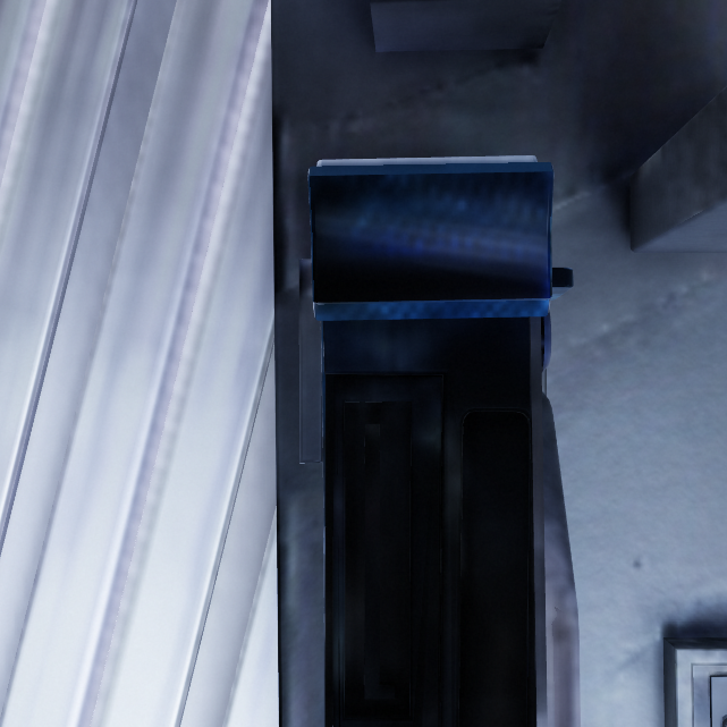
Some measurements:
Measured from the camera, is the drive caddy near (489, 702) farther than point (620, 133)? no
Measured from the camera, is point (410, 649) farther than point (683, 721)? no
Measured from the camera, is point (301, 366) farther than point (632, 676)? no
Measured from the camera, is point (719, 247) farther than point (703, 210)? yes
If you stretched a string from the drive caddy near (489, 702) straight to point (410, 649), how long would it be? 0.3 inches
Point (683, 721) is how far from point (719, 247)? 3.2 inches
